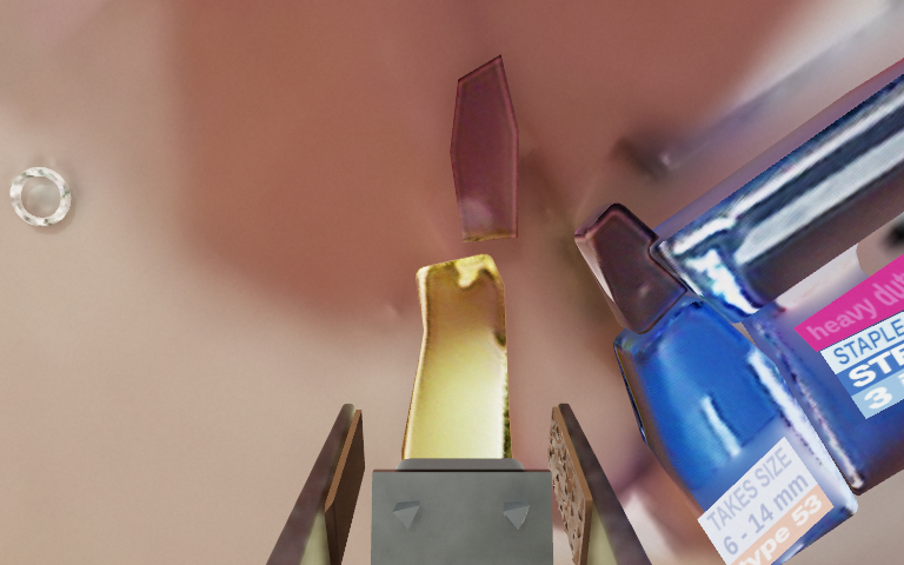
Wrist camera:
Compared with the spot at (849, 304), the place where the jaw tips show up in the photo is lower.
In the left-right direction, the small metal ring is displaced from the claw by 16.2 centimeters left.
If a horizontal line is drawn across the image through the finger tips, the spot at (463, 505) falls below it.
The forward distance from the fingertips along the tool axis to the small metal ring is 3.8 centimeters.
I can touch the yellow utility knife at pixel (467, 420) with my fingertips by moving 0.4 centimeters right, 0.2 centimeters up and 0.7 centimeters forward.
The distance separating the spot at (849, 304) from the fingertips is 14.2 centimeters.
